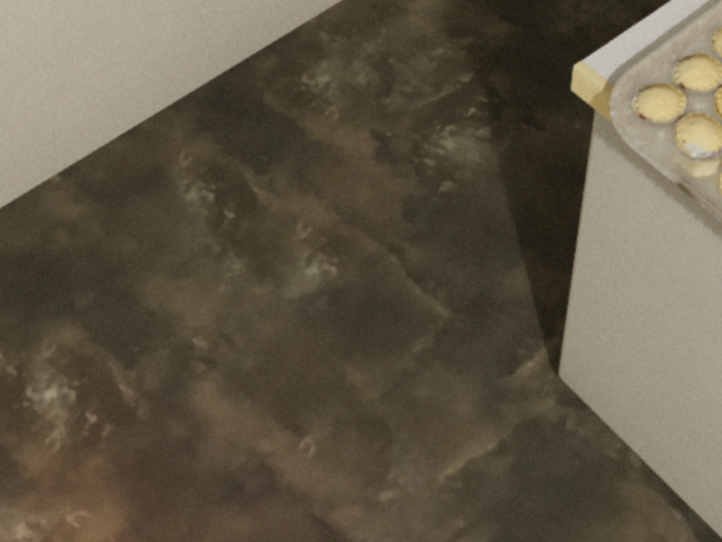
Looking through the camera, the point at <1, 352> is about 7.0ft away.
The estimated depth of the point at <339, 221> from the camera is 7.3ft.
When the point at <18, 405> and the point at <698, 65> are compared by distance to the camera, the closer is the point at <698, 65>.
From the lens, the point at <21, 145> is about 7.3ft away.
